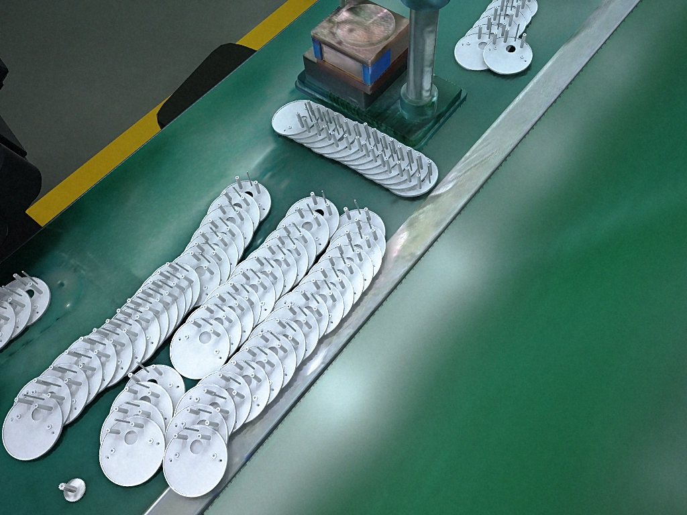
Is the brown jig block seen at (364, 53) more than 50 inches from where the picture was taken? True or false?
False

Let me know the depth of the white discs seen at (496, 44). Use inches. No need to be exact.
Its depth is about 32 inches.

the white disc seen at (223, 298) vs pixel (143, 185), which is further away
Pixel (143, 185) is the more distant one.

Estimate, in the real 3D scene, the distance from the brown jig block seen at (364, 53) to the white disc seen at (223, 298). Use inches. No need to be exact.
Around 13 inches.

